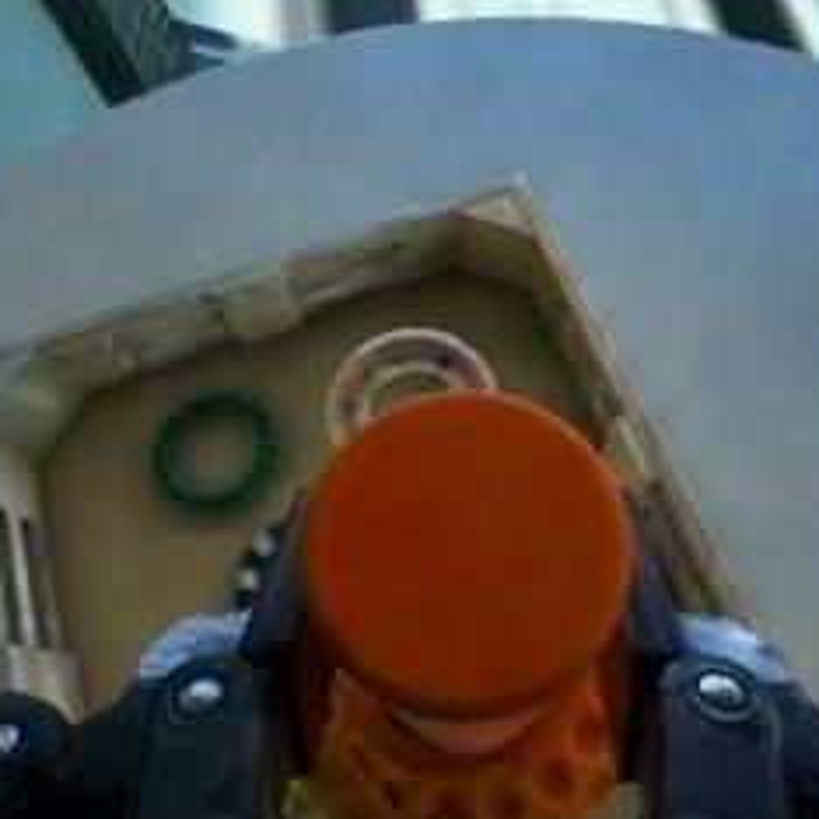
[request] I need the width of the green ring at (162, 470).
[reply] The green ring at (162, 470) measures 2.3 inches across.
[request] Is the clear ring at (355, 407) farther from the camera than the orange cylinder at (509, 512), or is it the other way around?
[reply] Between the clear ring at (355, 407) and the orange cylinder at (509, 512), the more distant from the lens is the clear ring.
